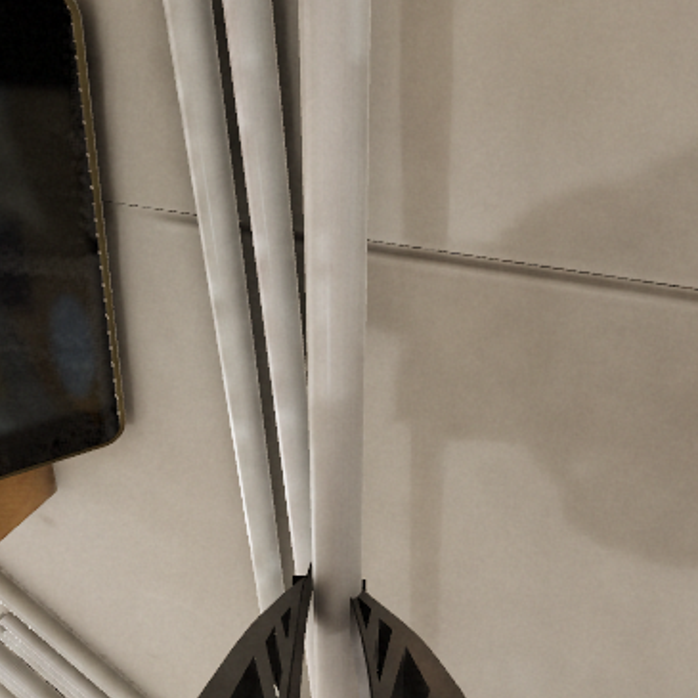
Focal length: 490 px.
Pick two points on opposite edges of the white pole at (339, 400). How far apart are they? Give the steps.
True size ≈ 1.2 cm
Opposite edges: (307, 400), (364, 400)
Size in pixels = 364 − 307 = 57 px
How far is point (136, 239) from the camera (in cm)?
17.2
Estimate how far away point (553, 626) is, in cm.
18.2
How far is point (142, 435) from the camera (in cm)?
21.7
